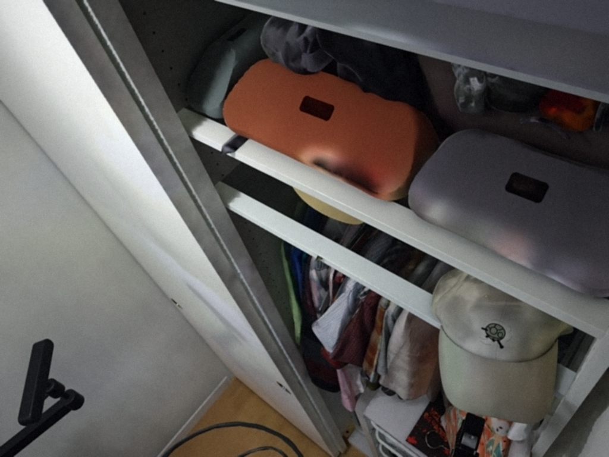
Operator: Less than 100 centimeters between the lens and the sliding closet door located at <46, 58>? Return a boolean.
Robot: true
Operator: What's the 3D distance the dark red shirt located at <366, 316> to the spot at pixel <433, 391>? No need to be exact.
Robot: 60 centimeters
Operator: which one closer to camera, the grey case located at <515, 185> or the pink shirt located at <347, 391>?
Robot: the grey case
Operator: How far is the sliding closet door located at <46, 58> from the grey case located at <515, 185>? No need to be exact.
Robot: 69 centimeters
